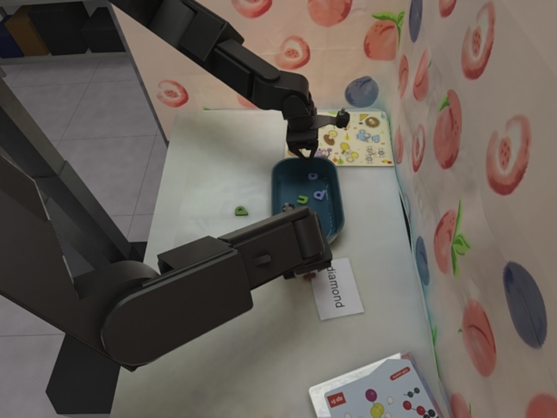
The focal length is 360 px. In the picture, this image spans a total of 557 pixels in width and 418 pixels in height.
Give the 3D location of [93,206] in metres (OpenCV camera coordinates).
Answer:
(-0.428, -0.007, 0.833)

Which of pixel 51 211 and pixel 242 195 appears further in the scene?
pixel 242 195

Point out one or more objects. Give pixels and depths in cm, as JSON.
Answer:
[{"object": "white diamond word card", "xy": [333, 294], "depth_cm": 74.8}, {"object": "wooden puzzle board", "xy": [342, 134], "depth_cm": 102.9}]

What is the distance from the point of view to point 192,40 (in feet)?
2.461

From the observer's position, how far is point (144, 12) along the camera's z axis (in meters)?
0.724

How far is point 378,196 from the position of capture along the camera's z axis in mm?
895

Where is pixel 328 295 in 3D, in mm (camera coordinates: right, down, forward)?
(105, 180, 747)

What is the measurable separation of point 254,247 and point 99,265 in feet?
1.778

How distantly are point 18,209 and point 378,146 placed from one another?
0.858 metres

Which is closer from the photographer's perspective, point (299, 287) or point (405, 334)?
point (405, 334)

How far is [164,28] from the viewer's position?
2.514 feet

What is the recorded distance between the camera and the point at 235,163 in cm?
99.2

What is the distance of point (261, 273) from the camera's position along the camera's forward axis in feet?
1.592

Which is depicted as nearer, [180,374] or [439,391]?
[439,391]

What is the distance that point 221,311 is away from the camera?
1.382 feet

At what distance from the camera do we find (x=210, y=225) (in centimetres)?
87.4

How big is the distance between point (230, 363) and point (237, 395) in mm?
57

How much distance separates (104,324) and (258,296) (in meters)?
0.428
